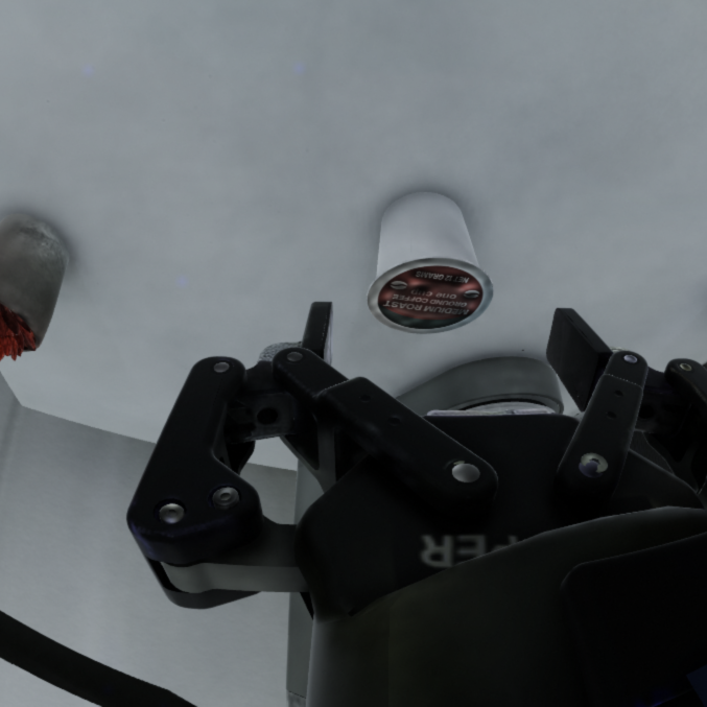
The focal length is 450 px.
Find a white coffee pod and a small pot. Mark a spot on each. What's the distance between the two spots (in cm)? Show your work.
White coffee pod: pixel (431, 231), depth ≈ 17.1 cm
Small pot: pixel (2, 317), depth ≈ 17.2 cm
Gap in the image plane ≈ 20.4 cm
Depth gap = 17.2 - 17.1 = 0.1 cm
Straight-line distance = √(gap in the image plane² + depth gap²) = √(20.4² + 0.1²) = 20.4 cm
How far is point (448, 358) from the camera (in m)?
0.306
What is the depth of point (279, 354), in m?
0.115
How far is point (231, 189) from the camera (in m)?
0.188
